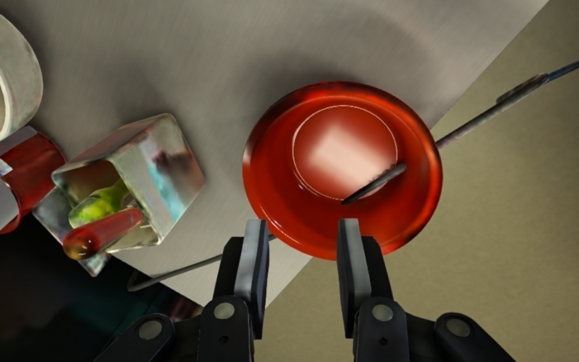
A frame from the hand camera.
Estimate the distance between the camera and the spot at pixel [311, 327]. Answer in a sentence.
Seen from the camera, the spot at pixel [311, 327] lies at a depth of 185.4 centimetres.
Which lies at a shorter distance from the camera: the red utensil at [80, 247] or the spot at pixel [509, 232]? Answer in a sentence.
Of the red utensil at [80, 247] and the spot at pixel [509, 232], nearest the camera position is the red utensil at [80, 247].
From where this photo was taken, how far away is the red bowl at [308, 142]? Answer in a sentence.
Seen from the camera, the red bowl at [308, 142] lies at a depth of 35.7 centimetres.
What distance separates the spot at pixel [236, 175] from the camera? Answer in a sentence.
The estimated depth of the spot at pixel [236, 175] from the camera is 40.6 centimetres.
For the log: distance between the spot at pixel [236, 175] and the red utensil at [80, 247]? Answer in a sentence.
The red utensil at [80, 247] lies at a distance from the spot at pixel [236, 175] of about 19.5 centimetres.
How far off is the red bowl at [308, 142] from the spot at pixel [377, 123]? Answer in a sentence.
The estimated distance from the red bowl at [308, 142] to the spot at pixel [377, 123] is 6.3 centimetres.
